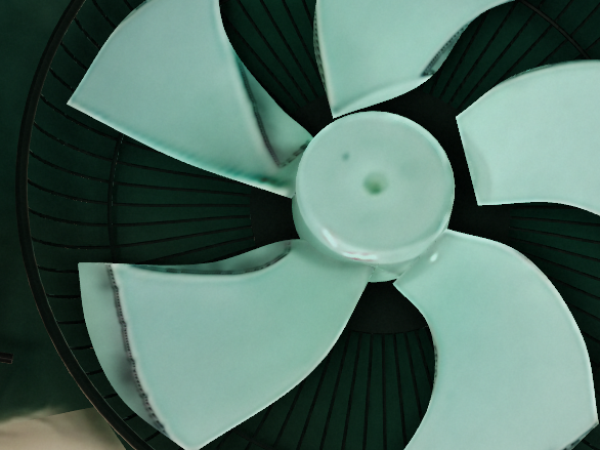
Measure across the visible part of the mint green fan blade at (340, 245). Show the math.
True span ≈ 16.1 cm
Edge pixels: (183, 448), (429, 132)
Span in pixels = √((429 − 183)² + (448 − 132)²) = 400 px
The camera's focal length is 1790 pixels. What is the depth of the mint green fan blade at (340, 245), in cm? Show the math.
Depth = focal length × true span ÷ span in pixels = 1790 × 16.1 ÷ 400 = 72.0 cm
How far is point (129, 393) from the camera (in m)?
0.684
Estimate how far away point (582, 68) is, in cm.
73.4
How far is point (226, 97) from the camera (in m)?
0.737
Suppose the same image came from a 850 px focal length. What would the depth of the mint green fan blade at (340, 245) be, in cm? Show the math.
Depth = focal length × true span ÷ span in pixels = 850 × 16.1 ÷ 400 = 34.2 cm
